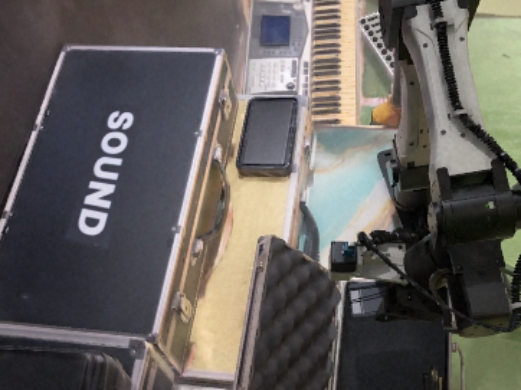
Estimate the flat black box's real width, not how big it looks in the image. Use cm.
Somewhere near 9.2 cm.
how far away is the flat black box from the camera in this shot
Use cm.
Looks like 109.5 cm.
